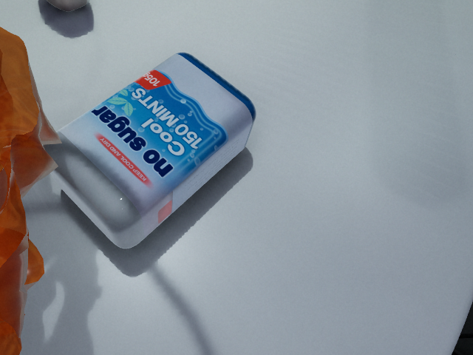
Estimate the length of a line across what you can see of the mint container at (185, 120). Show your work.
Physical size ≈ 9.4 cm
Edge pixels: (77, 205), (220, 76)
Apparent size = √((220 - 77)² + (205 - 76)²) = 193 px
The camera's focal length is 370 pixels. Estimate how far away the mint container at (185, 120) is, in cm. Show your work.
Distance = focal length · physical size / apparent size = 370 · 9.4 / 193 = 18.0 cm
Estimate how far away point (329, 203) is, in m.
0.202
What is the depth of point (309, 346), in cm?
16.8
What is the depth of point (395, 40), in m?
0.266
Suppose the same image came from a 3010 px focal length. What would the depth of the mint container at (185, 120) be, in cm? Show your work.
Distance = focal length · physical size / apparent size = 3010 · 9.4 / 193 = 146.6 cm
